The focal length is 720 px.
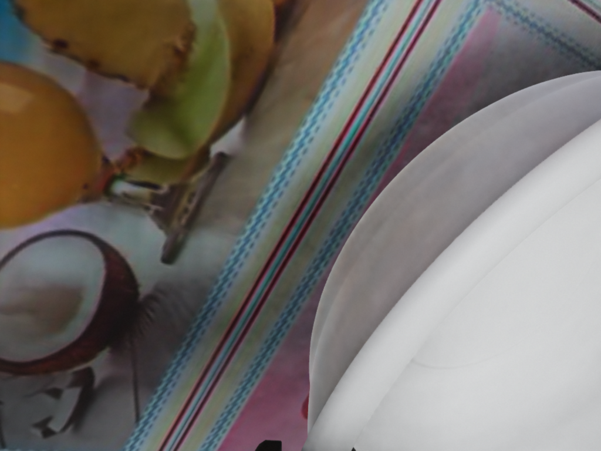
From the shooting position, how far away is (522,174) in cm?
9.0

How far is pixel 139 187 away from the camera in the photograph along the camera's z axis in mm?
132

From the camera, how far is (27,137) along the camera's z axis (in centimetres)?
11.8

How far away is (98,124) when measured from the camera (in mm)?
122

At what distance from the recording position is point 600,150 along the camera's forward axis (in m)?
0.08

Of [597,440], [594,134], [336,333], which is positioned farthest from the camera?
[597,440]

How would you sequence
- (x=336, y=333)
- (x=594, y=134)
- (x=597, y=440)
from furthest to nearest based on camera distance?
(x=597, y=440) > (x=336, y=333) > (x=594, y=134)

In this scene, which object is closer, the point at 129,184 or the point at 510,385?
the point at 129,184

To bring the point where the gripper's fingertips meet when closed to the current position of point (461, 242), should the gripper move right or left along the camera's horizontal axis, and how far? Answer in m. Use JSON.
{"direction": "right", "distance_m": 0.017}

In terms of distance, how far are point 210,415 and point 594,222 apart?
98 mm

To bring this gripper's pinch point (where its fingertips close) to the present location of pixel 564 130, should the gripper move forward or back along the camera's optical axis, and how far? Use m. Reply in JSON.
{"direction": "back", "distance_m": 0.021}

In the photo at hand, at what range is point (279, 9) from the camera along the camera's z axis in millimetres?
124

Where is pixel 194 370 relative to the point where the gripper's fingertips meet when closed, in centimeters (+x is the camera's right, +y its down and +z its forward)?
(-2.5, -0.6, 4.9)

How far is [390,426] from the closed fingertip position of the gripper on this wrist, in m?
0.05

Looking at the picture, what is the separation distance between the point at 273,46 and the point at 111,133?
0.03 meters

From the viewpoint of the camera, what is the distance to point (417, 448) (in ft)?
0.55

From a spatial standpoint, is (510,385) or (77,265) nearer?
(77,265)

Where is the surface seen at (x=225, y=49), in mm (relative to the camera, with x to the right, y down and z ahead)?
(-13, -30, 124)

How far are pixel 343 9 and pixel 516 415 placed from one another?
4.26 inches

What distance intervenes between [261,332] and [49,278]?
0.167 ft

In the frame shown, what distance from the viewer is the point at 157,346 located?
154mm

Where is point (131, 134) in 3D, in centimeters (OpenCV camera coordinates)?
(-2.9, -1.6, 12.6)

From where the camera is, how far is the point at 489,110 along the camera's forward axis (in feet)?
0.38

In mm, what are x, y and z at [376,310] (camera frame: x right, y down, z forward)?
(10, 11, 97)

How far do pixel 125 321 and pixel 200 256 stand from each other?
0.02m

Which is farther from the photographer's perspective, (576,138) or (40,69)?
(40,69)

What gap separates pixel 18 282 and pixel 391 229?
0.07 metres
